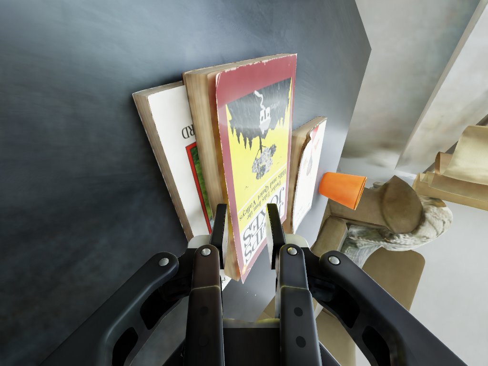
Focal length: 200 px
Prompt: Edge to edge, how wide is the orange cup at pixel 347,189 in millimetres? Don't use digits.
Response: sixty-six millimetres

Prompt: Depth of the book at pixel 159,107 from the viewer in millimetres? Don't use digits.
Response: ninety-nine millimetres

